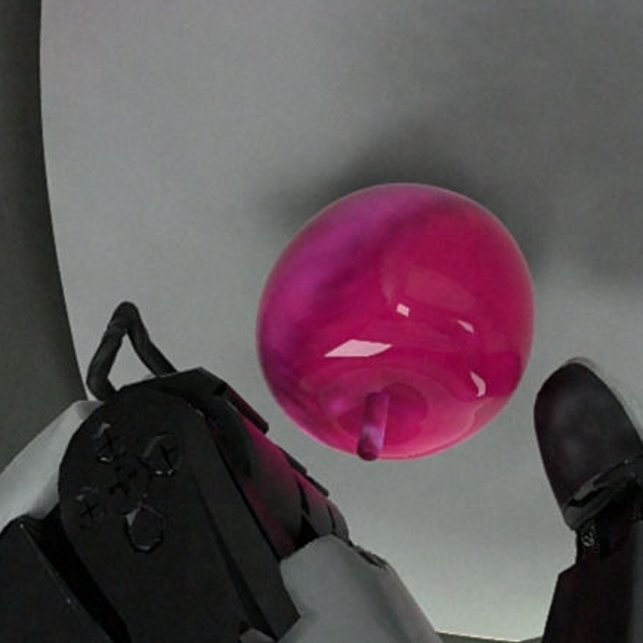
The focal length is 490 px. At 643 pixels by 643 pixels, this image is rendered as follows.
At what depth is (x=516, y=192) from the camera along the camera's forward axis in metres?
0.14

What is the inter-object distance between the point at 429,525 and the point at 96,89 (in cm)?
32.7

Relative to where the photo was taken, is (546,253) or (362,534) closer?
(546,253)

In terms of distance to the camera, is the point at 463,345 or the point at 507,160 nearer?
the point at 463,345

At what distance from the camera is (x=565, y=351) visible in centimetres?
17.9

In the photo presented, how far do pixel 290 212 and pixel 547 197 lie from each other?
0.286 feet

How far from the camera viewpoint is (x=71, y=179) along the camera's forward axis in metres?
0.18

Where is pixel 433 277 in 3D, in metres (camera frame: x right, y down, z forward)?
(0.024, -0.010, 0.103)

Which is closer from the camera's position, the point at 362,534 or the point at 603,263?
the point at 603,263

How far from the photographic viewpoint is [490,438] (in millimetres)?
231

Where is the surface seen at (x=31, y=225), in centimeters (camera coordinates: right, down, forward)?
(-31.2, -9.7, 45.1)

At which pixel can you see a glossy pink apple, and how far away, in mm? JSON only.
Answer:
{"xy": [352, 345], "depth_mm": 107}

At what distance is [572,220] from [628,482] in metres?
0.09

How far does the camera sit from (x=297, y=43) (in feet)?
0.41

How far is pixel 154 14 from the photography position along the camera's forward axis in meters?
0.12

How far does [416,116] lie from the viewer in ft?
0.43

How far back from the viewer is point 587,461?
0.10 m
